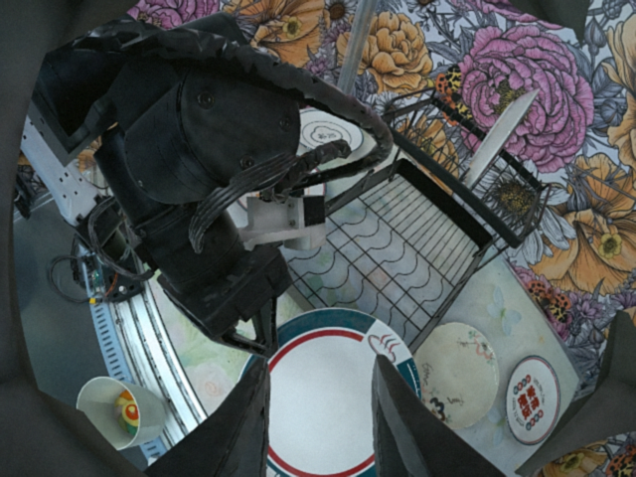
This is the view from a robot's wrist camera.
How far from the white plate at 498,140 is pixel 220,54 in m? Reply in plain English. Straight line: 0.314 meters.
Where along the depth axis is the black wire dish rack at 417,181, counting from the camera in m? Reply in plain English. It's roughly 0.622 meters from the lens.
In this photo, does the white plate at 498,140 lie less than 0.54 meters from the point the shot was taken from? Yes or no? yes
